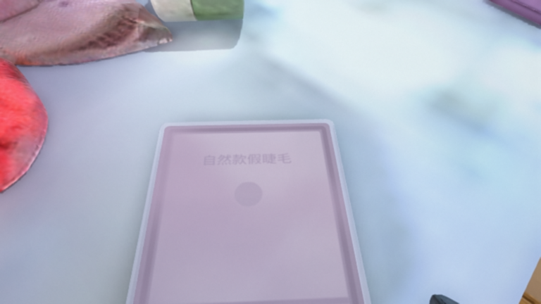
Input: Need the vertical delta between the gripper's pointing axis and point (131, 24) in end-effector coordinates. I need it in centimetres. Answer in JSON. Use signs: + is up.
Output: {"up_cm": 7.9}
Input: Moving forward 27 centimeters along where it's aimed, does the hand stay short of point (12, 50)? Answer in JSON.
Output: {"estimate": false}
Input: Where does point (52, 9) sit relative to the end effector, in its frame, along all three axes (centimetres)? Answer in JSON. Count right and up and forward as positive.
Output: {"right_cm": -11.5, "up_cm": 8.7, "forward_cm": 14.6}
Input: tell me up or down in the wrist image to point at point (12, 50)
Answer in JSON.
Output: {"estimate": "up"}
Input: How far do I need to slide sideways to line up with point (12, 50) (centimetres)? Answer in JSON. Use signs: + is right.
Output: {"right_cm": -12.7}
Input: Tool tip moves 18 centimeters along its heading. Still short of point (131, 24) afterwards? Answer in JSON.
Output: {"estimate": false}
Input: My fingers vs point (131, 24): how far apart, left to right (centimetres)? Answer in JSON. Positive means right.
Output: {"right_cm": -6.9}
